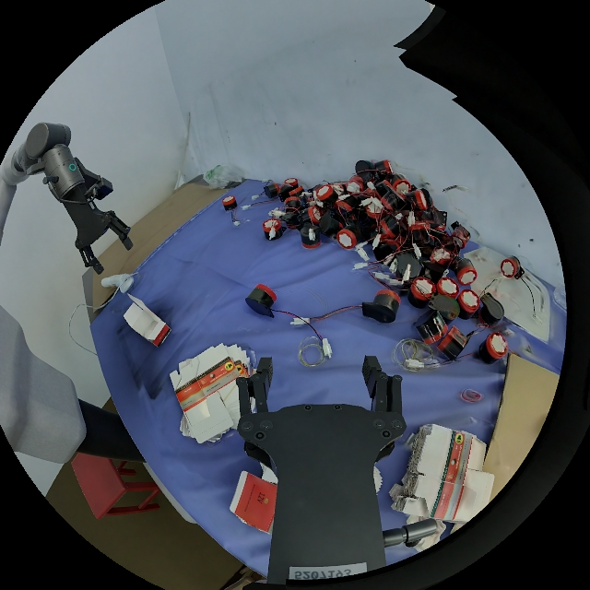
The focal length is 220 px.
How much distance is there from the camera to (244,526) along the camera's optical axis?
8.15 inches

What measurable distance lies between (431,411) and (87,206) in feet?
2.140

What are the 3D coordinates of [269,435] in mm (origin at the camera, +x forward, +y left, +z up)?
(95, 13, -70)

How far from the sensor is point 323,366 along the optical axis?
1.223ft

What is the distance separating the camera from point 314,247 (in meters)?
0.572

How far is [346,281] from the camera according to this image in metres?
0.491

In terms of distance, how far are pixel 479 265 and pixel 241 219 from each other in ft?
2.490

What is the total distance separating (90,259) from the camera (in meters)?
0.263

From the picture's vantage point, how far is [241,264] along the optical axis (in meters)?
0.578

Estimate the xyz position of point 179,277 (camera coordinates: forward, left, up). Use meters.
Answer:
(0.584, 0.336, 0.050)

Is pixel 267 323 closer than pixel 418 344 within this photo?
No

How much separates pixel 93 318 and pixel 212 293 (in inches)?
20.52

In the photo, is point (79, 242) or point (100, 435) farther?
point (100, 435)

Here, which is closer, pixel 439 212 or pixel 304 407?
pixel 304 407

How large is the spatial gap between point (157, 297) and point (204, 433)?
41.1cm

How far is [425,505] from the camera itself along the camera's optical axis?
0.151 metres

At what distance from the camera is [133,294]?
0.575 metres

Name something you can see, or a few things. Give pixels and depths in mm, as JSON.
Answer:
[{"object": "plastic bag", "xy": [225, 174], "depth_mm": 890}, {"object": "flat box", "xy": [206, 417], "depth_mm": 326}, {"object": "horn", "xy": [448, 343], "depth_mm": 315}]
